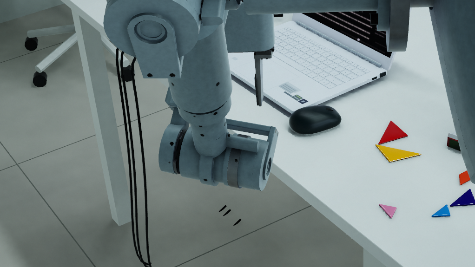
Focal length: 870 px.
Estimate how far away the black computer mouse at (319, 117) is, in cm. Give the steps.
Physical span ≈ 9.4 cm
Edges: (289, 124), (339, 114)
Apparent span = √((339 - 289)² + (124 - 114)²) = 51 px
Depth = focal length × physical span / apparent span = 870 × 9.4 / 51 = 160.4 cm
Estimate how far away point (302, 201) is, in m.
2.631
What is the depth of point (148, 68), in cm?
79.0
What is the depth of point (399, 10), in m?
0.698
